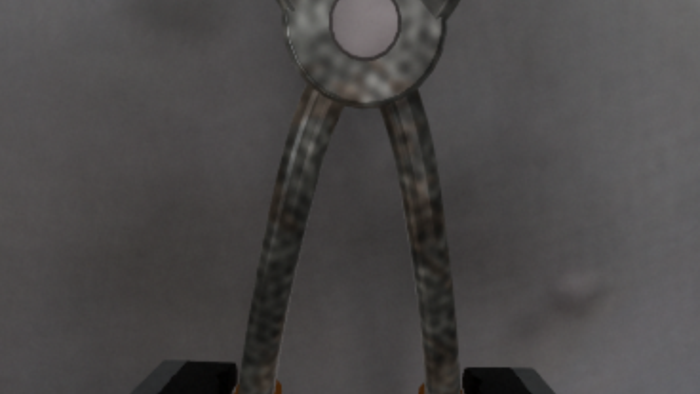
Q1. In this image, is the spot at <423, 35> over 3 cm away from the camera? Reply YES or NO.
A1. YES

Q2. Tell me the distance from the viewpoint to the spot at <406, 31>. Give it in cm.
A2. ~5.0 cm

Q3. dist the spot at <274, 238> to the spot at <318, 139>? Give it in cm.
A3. ~1.8 cm

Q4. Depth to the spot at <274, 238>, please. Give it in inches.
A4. ~2.4 in

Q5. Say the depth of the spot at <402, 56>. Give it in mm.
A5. ~51 mm

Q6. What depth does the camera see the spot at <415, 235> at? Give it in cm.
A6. ~6.1 cm

